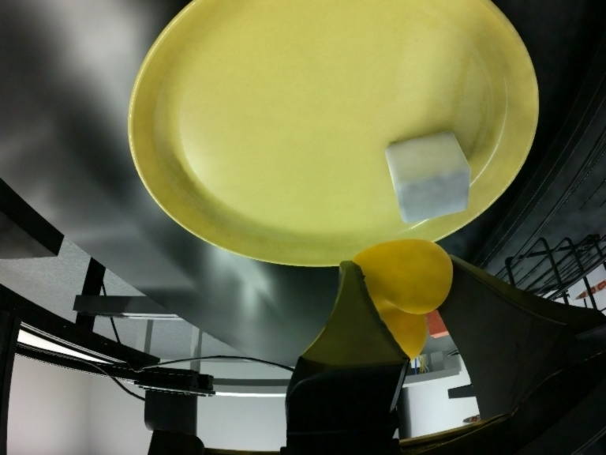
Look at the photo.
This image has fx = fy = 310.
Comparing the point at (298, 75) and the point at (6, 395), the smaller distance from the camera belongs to the point at (298, 75).
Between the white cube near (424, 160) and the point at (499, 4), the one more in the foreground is the point at (499, 4).
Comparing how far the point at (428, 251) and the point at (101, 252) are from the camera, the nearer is the point at (428, 251).
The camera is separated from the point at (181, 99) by 4 inches.
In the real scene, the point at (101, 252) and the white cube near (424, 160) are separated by 10 inches, point to point.
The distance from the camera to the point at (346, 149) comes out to 6 inches.
